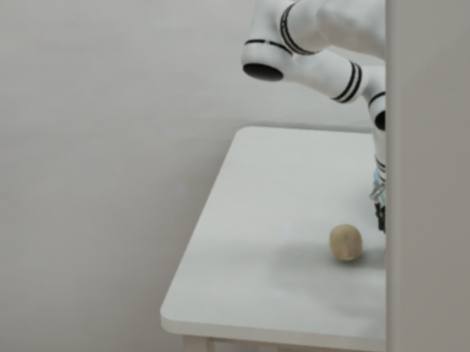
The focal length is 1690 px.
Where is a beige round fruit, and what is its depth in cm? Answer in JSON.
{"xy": [346, 248], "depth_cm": 262.2}
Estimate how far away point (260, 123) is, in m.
3.035
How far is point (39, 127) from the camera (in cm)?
314.8
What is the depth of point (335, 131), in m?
3.008
